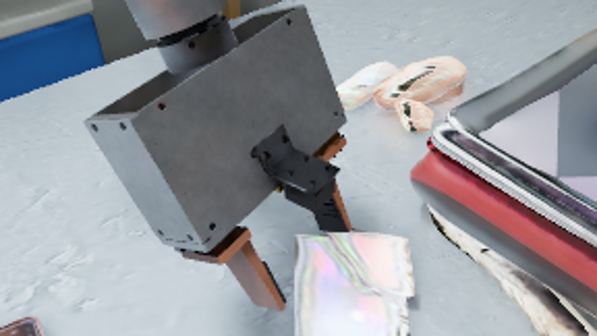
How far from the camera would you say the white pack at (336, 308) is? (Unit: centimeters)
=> The white pack at (336, 308) appears at a camera distance of 47.7 cm.
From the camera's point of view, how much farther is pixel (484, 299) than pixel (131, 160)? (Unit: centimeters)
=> Pixel (484, 299) is more remote from the camera than pixel (131, 160) by 20.9 cm.
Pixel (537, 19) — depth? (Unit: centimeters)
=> In camera coordinates, pixel (537, 19) has a depth of 96.8 cm.
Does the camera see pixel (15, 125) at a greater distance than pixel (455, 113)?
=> Yes.
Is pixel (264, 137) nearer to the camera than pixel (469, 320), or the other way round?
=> Depth-wise, of pixel (469, 320) and pixel (264, 137), the nearer is pixel (264, 137).
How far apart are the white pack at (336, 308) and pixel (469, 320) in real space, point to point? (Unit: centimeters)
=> The direct distance between the white pack at (336, 308) and pixel (469, 320) works out to 12.5 cm.
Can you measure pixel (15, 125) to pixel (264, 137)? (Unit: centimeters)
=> The straight-line distance between pixel (15, 125) and pixel (264, 137) is 48.2 cm.
